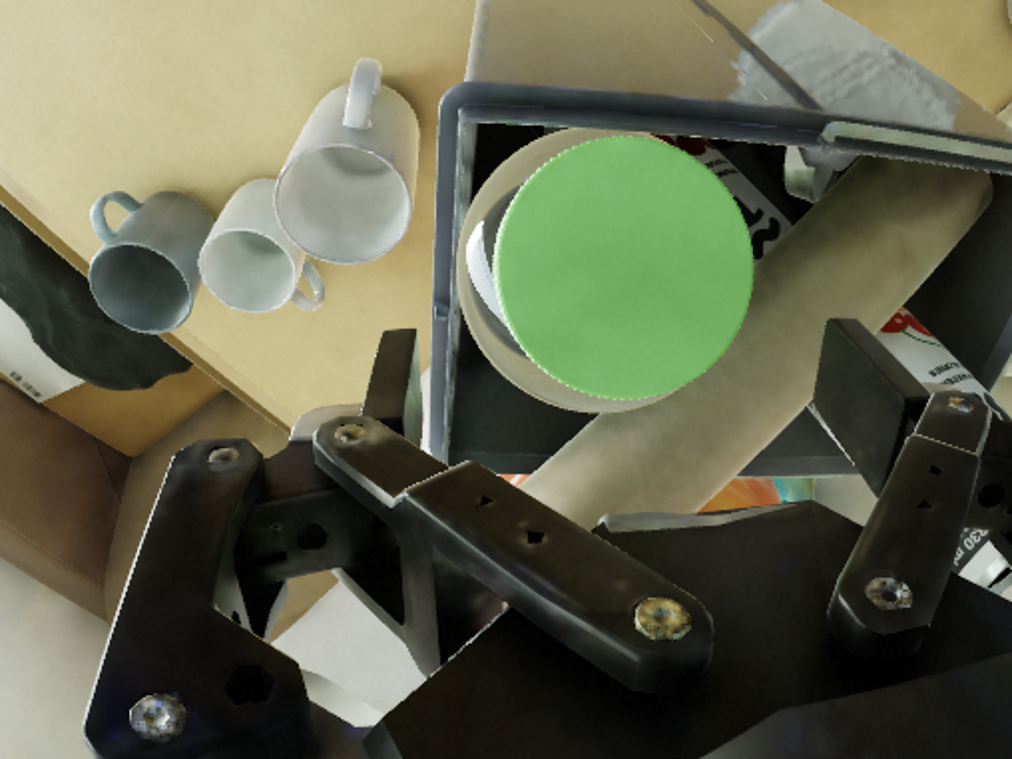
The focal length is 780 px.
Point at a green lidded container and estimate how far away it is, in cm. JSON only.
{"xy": [648, 305], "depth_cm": 17.0}
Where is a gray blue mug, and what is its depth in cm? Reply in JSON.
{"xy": [154, 242], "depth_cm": 54.6}
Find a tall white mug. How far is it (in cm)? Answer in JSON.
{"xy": [369, 142], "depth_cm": 46.5}
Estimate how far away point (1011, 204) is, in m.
0.247
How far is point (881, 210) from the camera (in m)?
0.244
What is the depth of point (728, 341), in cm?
17.0
